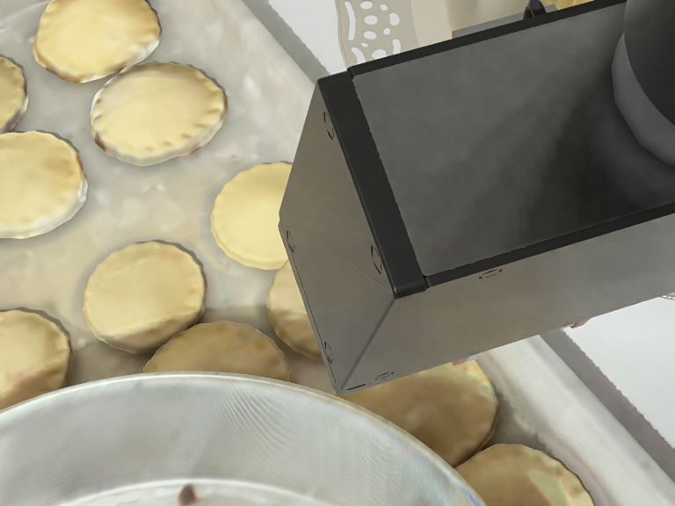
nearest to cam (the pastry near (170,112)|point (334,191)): point (334,191)
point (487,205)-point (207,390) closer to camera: point (487,205)
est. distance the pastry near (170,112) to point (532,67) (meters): 0.395
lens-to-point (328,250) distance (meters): 0.342
